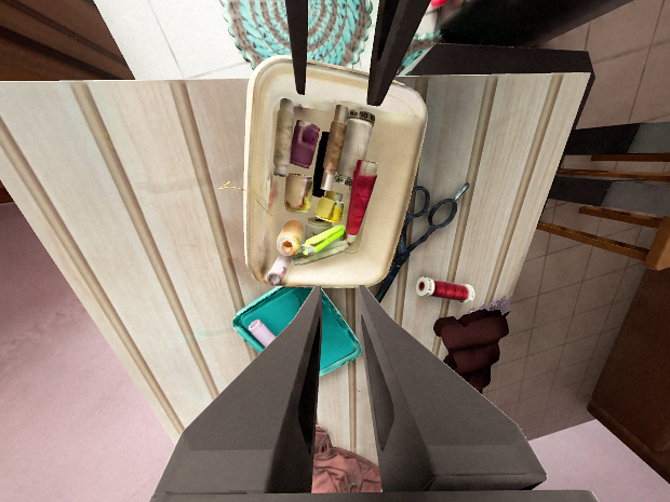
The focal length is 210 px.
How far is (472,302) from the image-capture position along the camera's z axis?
0.256 m

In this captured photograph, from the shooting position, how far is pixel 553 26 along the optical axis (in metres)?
0.645

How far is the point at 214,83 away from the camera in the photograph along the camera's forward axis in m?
0.138

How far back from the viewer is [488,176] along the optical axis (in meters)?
0.194

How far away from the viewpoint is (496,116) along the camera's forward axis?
0.568 ft

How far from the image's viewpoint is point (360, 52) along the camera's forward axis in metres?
0.730

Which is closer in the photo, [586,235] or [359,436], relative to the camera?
[359,436]

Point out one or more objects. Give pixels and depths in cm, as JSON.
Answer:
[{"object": "wooden stool", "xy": [668, 244], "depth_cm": 70.1}, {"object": "crimson thread spool", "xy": [361, 201], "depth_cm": 14.9}, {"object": "purple thread spool", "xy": [299, 154], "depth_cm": 14.6}, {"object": "yellow thread spool", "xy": [334, 214], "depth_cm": 16.2}]

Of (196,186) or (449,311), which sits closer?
(196,186)

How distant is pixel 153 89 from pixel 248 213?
0.110 meters

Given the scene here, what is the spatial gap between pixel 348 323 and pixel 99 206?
0.793ft

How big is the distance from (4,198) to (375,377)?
57.6cm

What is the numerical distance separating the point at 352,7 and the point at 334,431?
1.135 metres

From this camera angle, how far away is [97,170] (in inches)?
5.84

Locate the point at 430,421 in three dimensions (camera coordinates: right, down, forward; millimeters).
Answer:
(18, 32, 41)

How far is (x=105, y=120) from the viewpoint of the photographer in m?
0.138

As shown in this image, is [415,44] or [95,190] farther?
[415,44]

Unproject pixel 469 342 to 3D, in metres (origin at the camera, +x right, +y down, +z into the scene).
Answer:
(0.156, 0.106, 0.247)
